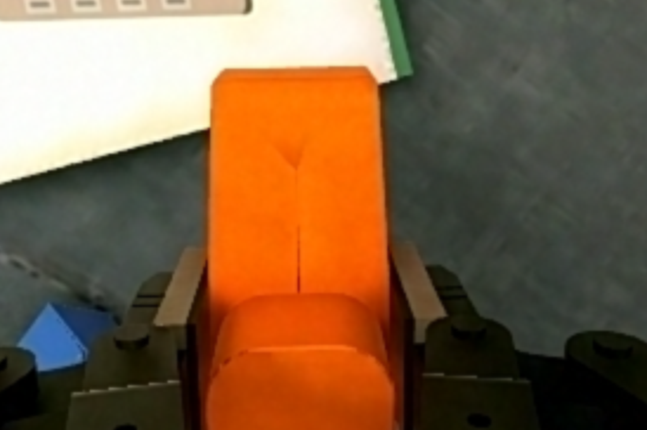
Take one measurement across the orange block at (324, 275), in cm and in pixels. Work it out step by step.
Actual span ≈ 3.1 cm
Opposite edges: (208, 275), (389, 275)
Span in pixels = 389 - 208 = 181 px
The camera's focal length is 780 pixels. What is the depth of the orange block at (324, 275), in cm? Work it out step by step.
Depth = focal length * actual span / span in pixels = 780 * 3.1 / 181 = 13.4 cm
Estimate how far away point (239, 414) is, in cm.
11.5
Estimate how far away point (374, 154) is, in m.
0.139
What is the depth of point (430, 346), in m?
0.106
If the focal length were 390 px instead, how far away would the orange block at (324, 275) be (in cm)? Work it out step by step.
Depth = focal length * actual span / span in pixels = 390 * 3.1 / 181 = 6.7 cm
